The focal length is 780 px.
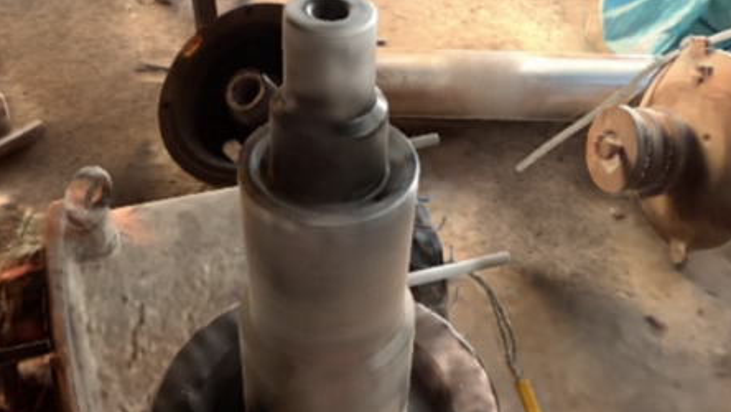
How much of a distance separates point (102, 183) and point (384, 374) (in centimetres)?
44.5

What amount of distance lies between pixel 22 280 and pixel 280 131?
0.529 m

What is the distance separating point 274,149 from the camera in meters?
0.153

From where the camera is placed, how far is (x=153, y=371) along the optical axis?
57.4 cm

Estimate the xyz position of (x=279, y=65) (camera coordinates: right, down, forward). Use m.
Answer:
(-0.119, -0.195, 1.088)

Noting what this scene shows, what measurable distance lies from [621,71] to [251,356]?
105.8 centimetres

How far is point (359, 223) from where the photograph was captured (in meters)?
0.149

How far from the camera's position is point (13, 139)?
1123 mm

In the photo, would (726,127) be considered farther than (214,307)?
Yes

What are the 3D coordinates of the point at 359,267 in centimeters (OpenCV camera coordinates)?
(-0.1, 1.2, 15.8)

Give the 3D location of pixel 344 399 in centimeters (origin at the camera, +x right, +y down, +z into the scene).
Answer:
(-0.5, 4.5, 18.3)

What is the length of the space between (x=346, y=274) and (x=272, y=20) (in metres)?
0.949

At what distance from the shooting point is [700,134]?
890 mm

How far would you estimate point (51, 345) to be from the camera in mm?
542

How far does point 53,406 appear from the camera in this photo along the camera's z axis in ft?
1.940

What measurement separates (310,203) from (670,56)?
3.169ft

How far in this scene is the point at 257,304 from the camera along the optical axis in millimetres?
176

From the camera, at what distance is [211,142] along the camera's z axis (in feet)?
3.501

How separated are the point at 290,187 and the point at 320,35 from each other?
0.034 m

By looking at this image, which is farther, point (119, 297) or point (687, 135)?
point (687, 135)
